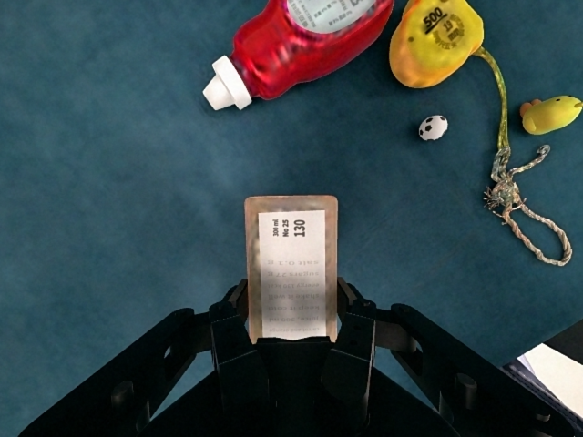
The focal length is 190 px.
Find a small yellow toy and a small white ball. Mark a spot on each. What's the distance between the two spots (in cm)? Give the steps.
Small yellow toy: pixel (541, 114), depth ≈ 18.1 cm
Small white ball: pixel (433, 127), depth ≈ 18.0 cm
Offset across the image ≈ 10.7 cm
Depth offset = 18.1 - 18.0 = 0.1 cm
Total distance = √(offset across the image² + depth offset²) = √(10.7² + 0.1²) = 10.7 cm
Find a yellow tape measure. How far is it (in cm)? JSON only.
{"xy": [431, 33], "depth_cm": 15.9}
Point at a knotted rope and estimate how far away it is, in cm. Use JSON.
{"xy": [503, 188], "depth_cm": 19.5}
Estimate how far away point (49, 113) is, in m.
0.194
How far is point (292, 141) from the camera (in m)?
0.199
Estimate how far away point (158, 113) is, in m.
0.195
